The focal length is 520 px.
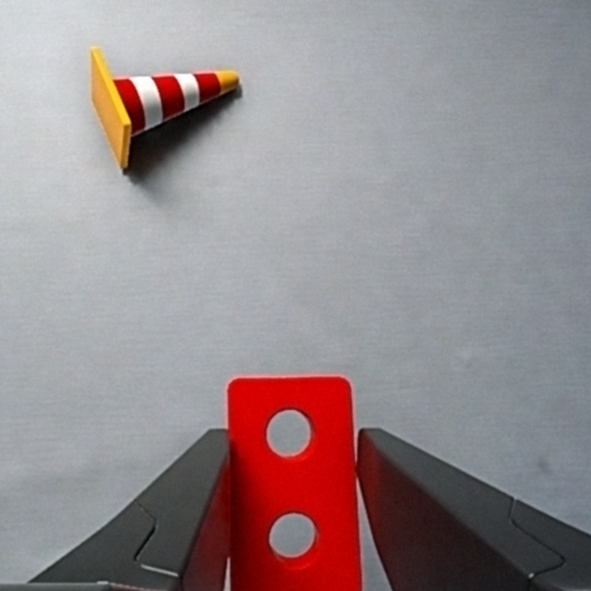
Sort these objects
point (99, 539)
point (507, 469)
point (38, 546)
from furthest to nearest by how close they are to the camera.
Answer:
point (507, 469) → point (38, 546) → point (99, 539)

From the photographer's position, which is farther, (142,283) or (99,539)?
(142,283)

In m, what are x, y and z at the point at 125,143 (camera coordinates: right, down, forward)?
(-0.053, -0.047, 0.156)

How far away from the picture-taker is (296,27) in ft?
0.618

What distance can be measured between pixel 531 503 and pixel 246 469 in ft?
0.369

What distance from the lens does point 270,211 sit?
17.7 cm

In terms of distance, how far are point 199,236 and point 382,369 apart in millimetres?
74

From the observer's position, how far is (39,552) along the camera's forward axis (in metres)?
0.152

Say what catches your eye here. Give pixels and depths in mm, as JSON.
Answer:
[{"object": "red block", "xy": [259, 504], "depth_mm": 103}]

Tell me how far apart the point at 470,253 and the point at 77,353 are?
13.4 centimetres

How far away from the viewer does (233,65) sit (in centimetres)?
18.3

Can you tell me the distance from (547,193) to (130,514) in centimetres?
17.6

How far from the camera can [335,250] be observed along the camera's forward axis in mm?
178

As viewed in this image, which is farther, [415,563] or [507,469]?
[507,469]

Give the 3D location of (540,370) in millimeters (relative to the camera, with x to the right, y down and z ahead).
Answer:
(77, 24, 182)

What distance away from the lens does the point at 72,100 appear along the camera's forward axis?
174mm

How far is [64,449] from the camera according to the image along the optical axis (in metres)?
0.157

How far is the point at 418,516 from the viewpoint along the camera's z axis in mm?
79
